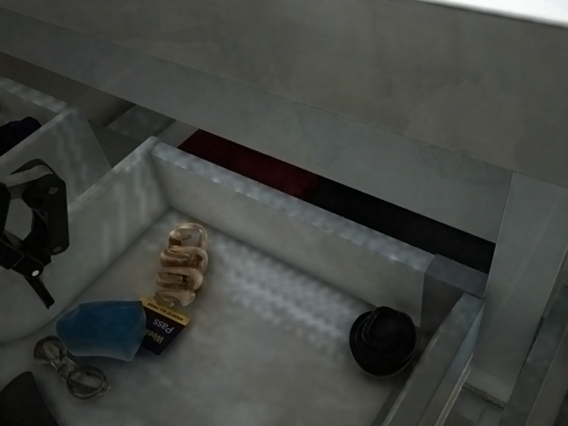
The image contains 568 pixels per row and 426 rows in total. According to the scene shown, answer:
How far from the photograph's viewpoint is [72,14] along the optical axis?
14.26 inches

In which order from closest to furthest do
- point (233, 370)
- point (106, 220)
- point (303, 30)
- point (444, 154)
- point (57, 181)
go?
point (303, 30)
point (444, 154)
point (57, 181)
point (233, 370)
point (106, 220)

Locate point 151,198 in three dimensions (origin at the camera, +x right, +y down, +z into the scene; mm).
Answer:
(-118, -13, 490)

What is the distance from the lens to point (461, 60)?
213 mm

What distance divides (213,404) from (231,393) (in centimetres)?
1.4

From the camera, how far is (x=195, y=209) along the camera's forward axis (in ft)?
1.597

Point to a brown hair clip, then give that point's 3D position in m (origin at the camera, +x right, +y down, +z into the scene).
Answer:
[181,285], at (-0.082, 0.057, 0.438)

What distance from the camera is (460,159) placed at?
0.280 metres

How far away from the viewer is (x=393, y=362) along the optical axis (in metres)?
0.358

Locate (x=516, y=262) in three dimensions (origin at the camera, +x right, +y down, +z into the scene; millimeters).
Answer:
(125, 27, 297)

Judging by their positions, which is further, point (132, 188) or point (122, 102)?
point (122, 102)

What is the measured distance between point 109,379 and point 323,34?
0.962ft

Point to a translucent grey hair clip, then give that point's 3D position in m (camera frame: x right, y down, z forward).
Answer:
(58, 360), at (-0.168, 0.110, 0.410)

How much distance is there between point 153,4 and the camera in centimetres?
30.5

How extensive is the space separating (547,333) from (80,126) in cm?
43.7

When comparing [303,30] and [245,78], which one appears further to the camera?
[245,78]

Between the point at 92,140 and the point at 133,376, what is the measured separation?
0.255 m

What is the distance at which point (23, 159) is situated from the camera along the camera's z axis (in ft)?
1.620

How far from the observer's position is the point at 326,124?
0.323 meters
